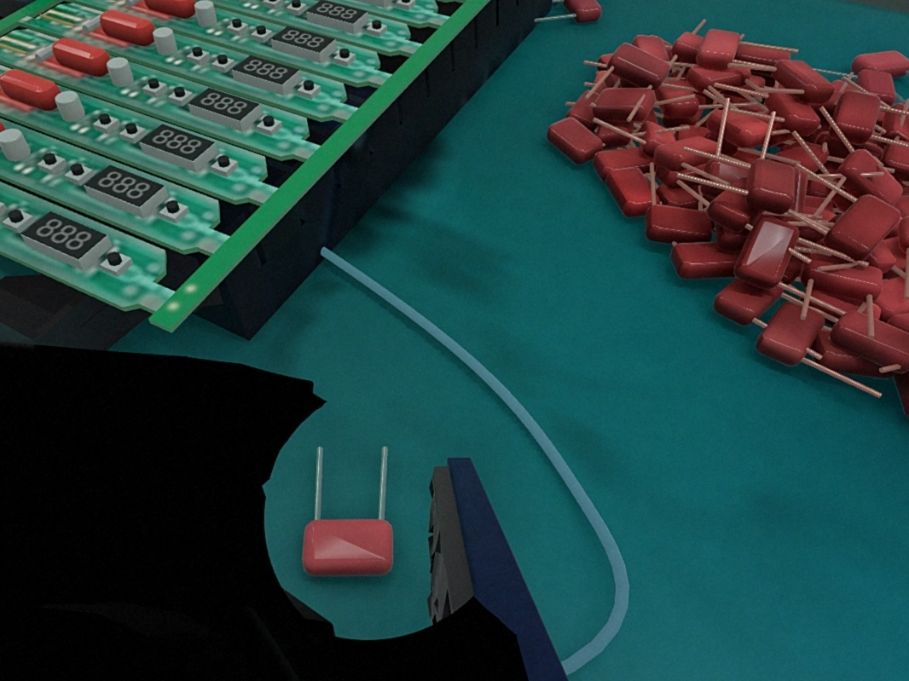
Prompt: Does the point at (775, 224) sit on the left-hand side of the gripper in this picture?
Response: No.

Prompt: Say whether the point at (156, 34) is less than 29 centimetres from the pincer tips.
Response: Yes.

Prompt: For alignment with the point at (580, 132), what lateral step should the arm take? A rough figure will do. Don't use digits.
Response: Six centimetres to the right.

